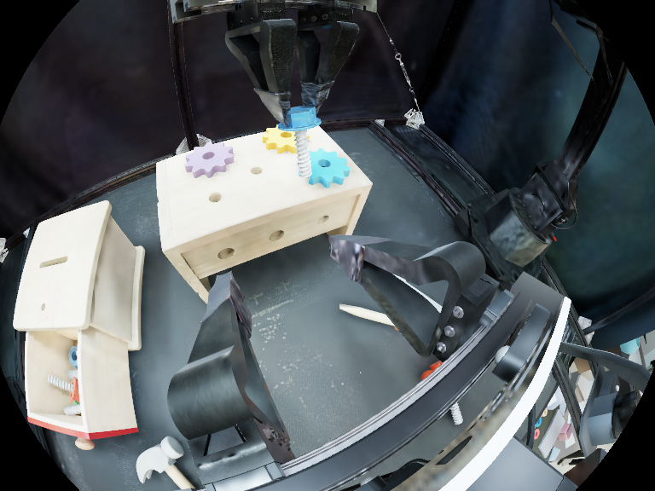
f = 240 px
Measure the light blue gear seen at (338, 164) to the purple gear seen at (197, 168), straight line.
I'd say 13.9 cm.
Between the purple gear seen at (197, 168) and the blue toy screw seen at (304, 118), what's closest to the camera?
The blue toy screw, I think.
hey which is further back, the spot at pixel (528, 215) or the hammer seen at (161, 460)
The spot at pixel (528, 215), I'd say.
